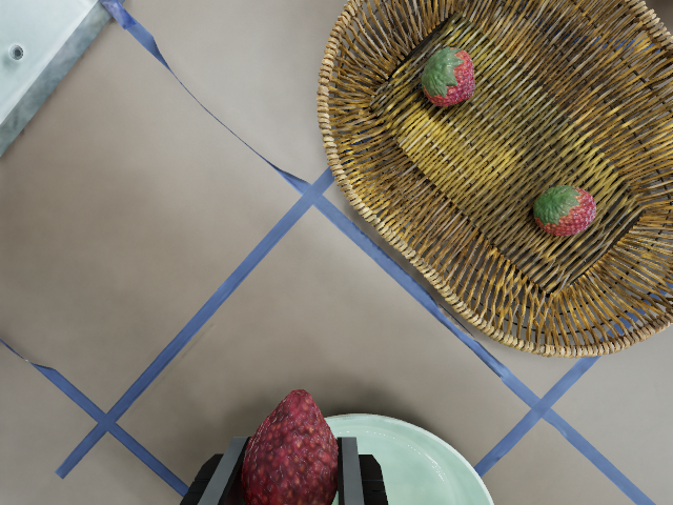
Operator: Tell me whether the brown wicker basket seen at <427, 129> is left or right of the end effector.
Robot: right
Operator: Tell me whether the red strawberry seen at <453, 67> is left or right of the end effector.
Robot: right
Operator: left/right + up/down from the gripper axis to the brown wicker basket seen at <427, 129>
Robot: 7.7 cm to the right / 15.1 cm up
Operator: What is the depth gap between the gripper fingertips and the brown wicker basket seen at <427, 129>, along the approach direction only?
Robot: about 12.3 cm
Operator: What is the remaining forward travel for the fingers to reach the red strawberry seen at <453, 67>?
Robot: about 9.1 cm
